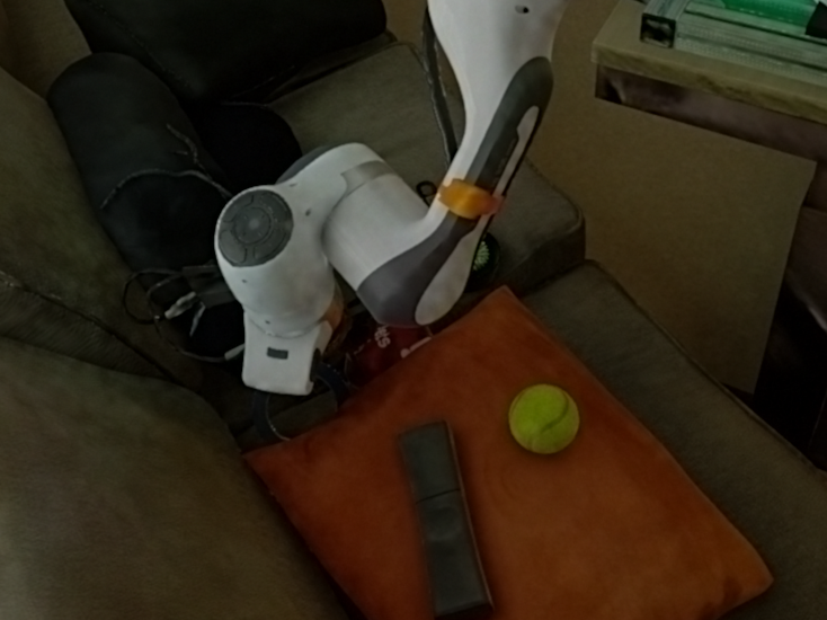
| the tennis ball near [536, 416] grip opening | 63 mm |
